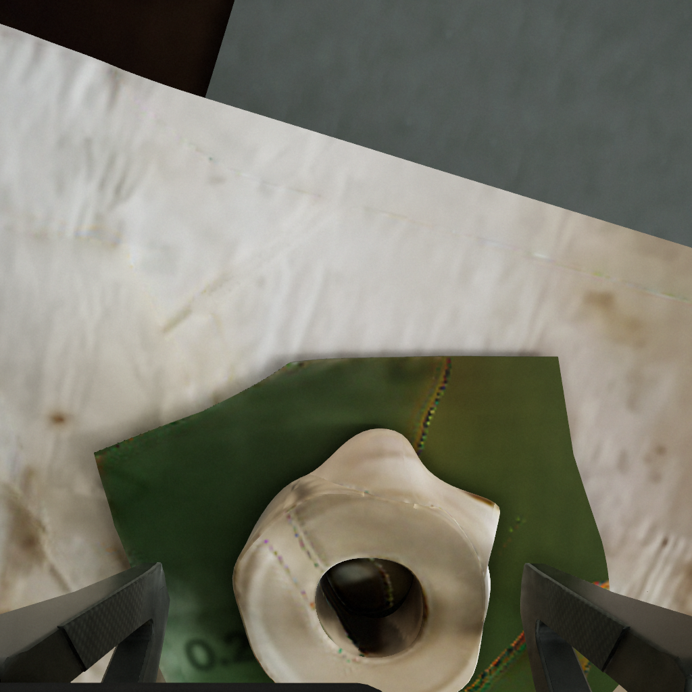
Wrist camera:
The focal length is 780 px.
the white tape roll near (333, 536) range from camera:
17.2 cm
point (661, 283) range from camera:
17.7 cm
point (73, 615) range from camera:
12.5 cm
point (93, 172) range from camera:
17.5 cm
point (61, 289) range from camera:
18.1 cm
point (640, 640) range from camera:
11.4 cm
